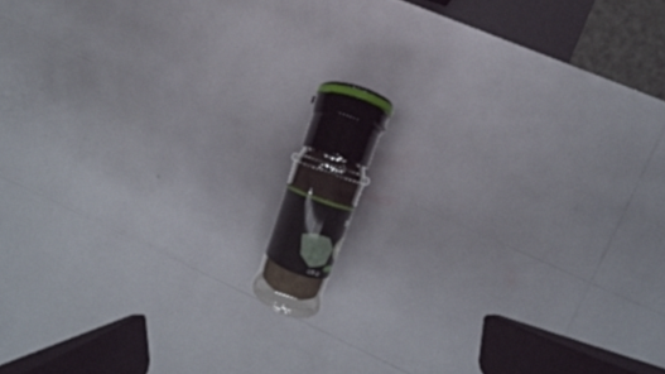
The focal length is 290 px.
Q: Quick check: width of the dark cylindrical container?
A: About 0.035 m.
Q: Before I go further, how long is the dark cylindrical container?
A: About 0.111 m.
